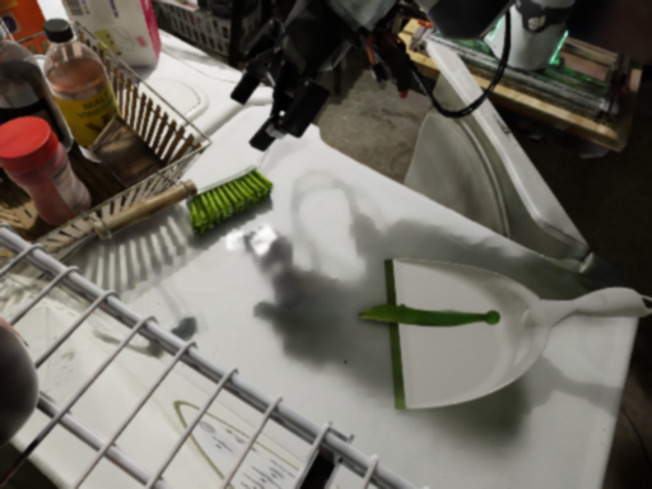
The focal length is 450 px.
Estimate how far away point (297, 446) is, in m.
0.478
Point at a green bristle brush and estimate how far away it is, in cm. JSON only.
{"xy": [219, 195], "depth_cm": 63.1}
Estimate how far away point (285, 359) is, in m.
0.531
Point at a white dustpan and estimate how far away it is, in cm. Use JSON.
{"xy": [427, 350], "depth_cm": 55.5}
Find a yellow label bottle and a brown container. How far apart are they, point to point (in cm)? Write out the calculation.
Yellow label bottle: pixel (84, 82), depth ≈ 53.3 cm
Brown container: pixel (126, 143), depth ≈ 56.2 cm
Offset across the image ≈ 7.6 cm
Depth offset = 56.2 − 53.3 = 2.9 cm
Distance = √(offset across the image² + depth offset²) = √(7.6² + 2.9²) = 8.1 cm
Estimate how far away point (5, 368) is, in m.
0.159
